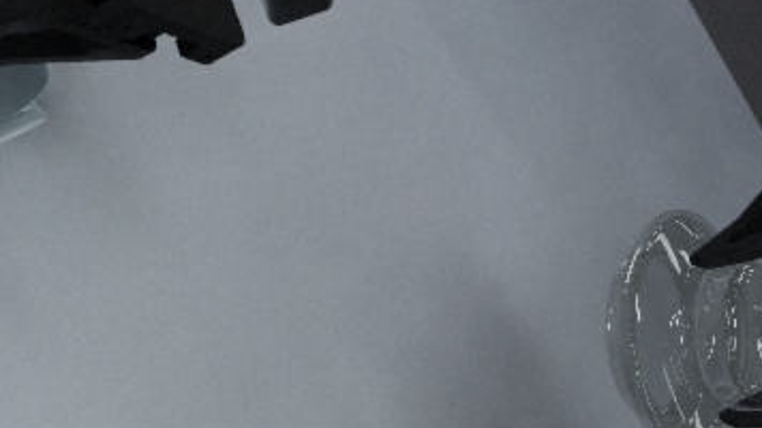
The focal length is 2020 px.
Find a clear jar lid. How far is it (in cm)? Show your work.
Pixel: (720, 324)
Edges: (636, 237), (753, 410)
Span in pixels = √((753 - 636)² + (410 - 237)²) = 209 px
Physical span ≈ 7.9 cm
Distance = focal length · physical span / span in pixels = 2020 · 7.9 / 209 = 76.4 cm
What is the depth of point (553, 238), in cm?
104.9
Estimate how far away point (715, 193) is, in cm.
119.4
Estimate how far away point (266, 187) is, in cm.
87.0
